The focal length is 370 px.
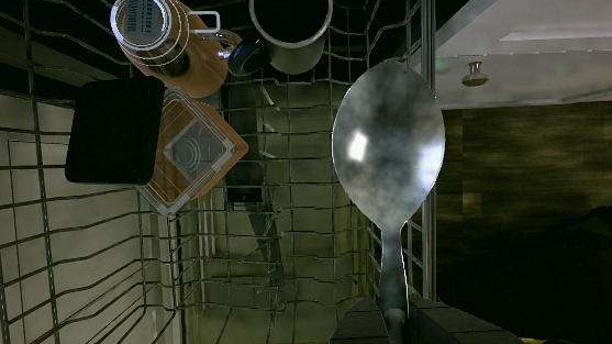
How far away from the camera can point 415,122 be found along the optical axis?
0.447 feet

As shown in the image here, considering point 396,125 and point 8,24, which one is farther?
point 8,24

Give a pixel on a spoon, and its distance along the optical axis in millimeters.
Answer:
(376, 151), 143 millimeters

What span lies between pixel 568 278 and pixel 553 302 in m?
0.069

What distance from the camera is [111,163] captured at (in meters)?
0.338

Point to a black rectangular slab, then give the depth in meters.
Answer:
(96,142), 0.351 meters

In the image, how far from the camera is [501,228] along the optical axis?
108.8 centimetres

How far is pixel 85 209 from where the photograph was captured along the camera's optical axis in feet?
2.221

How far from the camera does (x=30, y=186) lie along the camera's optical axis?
54.6 centimetres

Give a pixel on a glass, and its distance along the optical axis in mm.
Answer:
[165,43], 305 mm

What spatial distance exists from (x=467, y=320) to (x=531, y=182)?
1.156 meters

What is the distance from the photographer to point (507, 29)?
34.8 cm

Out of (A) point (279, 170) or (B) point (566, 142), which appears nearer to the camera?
(A) point (279, 170)

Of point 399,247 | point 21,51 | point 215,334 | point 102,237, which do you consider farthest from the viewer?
point 215,334

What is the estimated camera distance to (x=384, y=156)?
5.65 inches

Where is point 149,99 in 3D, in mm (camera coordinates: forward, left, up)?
(330, 137, 64)

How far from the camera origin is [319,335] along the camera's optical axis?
802mm

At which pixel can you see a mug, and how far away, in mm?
(301, 13), 324 mm

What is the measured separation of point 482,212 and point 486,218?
20 mm

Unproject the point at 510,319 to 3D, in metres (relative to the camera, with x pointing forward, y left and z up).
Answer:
(0.864, -0.496, -0.357)

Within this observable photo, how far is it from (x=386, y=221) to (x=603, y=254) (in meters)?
1.016
